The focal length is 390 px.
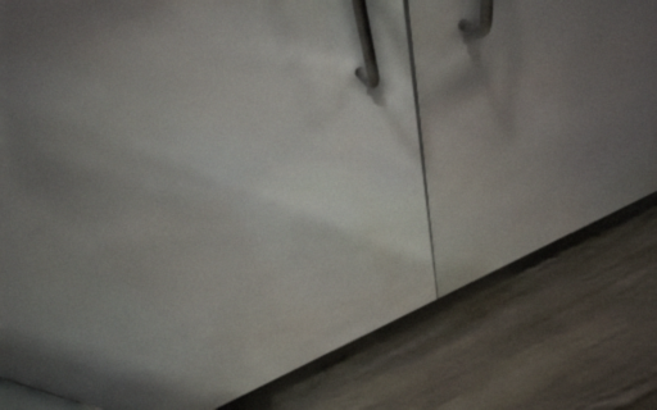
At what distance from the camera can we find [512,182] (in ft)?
1.45

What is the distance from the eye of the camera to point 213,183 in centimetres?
29.5

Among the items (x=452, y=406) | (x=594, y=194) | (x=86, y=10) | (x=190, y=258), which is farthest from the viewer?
(x=452, y=406)

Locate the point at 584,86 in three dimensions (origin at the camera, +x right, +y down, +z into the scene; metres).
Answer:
(0.247, -0.114, 0.372)

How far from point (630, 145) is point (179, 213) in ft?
1.73

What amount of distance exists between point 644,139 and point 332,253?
1.367 feet

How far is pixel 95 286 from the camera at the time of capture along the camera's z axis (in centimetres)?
32.3

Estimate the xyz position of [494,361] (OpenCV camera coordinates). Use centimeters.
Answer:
(25.8, 24.4, 59.9)

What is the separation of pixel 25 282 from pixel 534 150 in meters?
0.48

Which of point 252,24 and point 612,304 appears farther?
point 612,304

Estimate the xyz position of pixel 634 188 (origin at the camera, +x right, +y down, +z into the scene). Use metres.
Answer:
(0.449, -0.024, 0.567)

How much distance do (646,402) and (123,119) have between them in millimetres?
700

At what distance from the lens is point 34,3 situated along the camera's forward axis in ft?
0.61

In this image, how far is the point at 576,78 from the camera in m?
0.36

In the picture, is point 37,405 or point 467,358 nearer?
point 37,405

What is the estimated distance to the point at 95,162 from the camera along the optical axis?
250mm

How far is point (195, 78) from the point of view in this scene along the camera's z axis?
237 millimetres

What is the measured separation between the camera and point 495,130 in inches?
14.54

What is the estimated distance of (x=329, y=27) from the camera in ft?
0.81

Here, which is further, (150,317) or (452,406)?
(452,406)

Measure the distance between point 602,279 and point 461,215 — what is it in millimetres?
365

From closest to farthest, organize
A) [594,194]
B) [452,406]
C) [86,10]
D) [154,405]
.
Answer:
[86,10] → [154,405] → [594,194] → [452,406]

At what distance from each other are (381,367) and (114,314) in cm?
43.5
